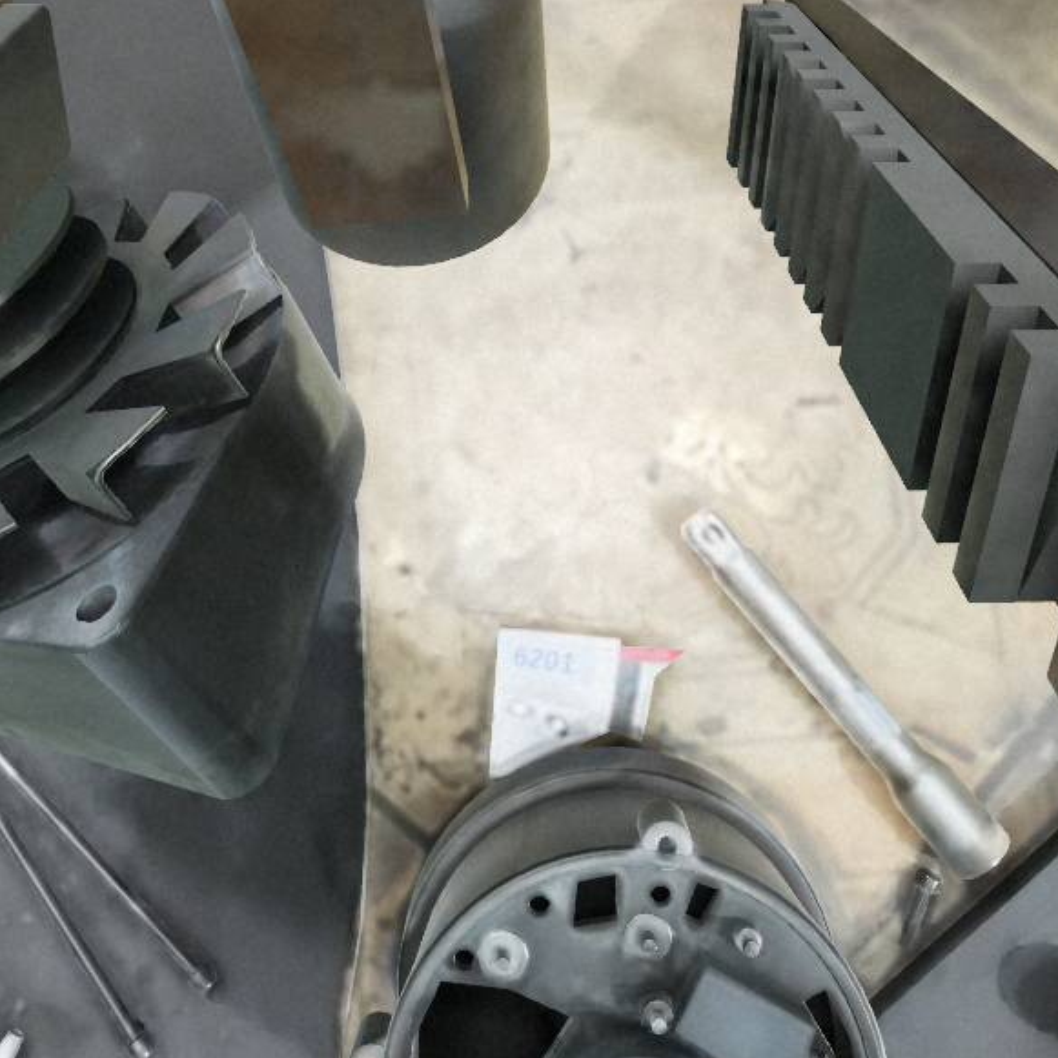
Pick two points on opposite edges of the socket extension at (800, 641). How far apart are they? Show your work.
Real size ≈ 13.5 cm
Opposite edges: (693, 514), (992, 868)
Apparent size = √((992 - 693)² + (868 - 514)²) = 463 px
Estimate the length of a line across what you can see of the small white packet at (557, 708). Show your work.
Real size ≈ 4.8 cm
Opposite edges: (493, 701), (646, 718)
Apparent size = √((646 - 493)² + (718 - 701)²) = 154 px
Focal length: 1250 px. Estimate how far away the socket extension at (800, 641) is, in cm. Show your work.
Depth = focal length × real size / apparent size = 1250 × 13.5 / 463 = 36.4 cm
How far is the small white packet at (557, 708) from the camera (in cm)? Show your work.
Depth = focal length × real size / apparent size = 1250 × 4.8 / 154 = 39.0 cm
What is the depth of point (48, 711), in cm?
28.7
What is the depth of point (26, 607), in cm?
27.1
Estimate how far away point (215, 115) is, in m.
0.41
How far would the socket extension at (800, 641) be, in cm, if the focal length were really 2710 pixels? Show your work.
Depth = focal length × real size / apparent size = 2710 × 13.5 / 463 = 79.0 cm
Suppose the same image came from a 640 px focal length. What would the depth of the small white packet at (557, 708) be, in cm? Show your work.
Depth = focal length × real size / apparent size = 640 × 4.8 / 154 = 19.9 cm
